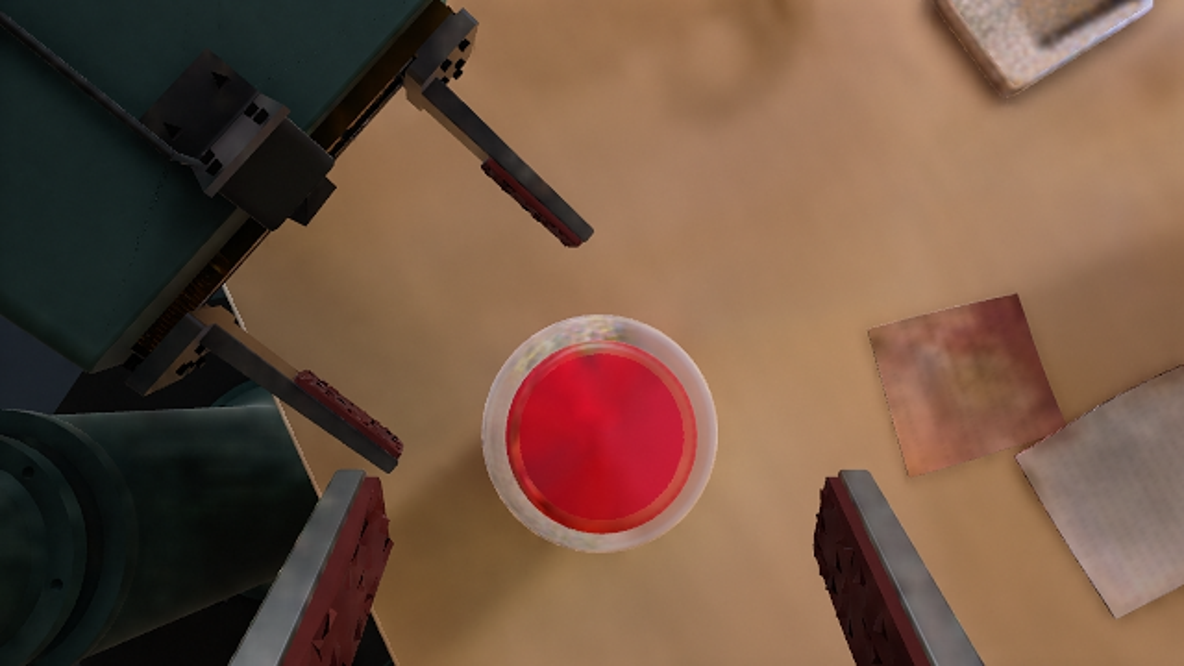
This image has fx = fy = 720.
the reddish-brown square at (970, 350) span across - 7.4 cm
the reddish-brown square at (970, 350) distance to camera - 33.4 cm
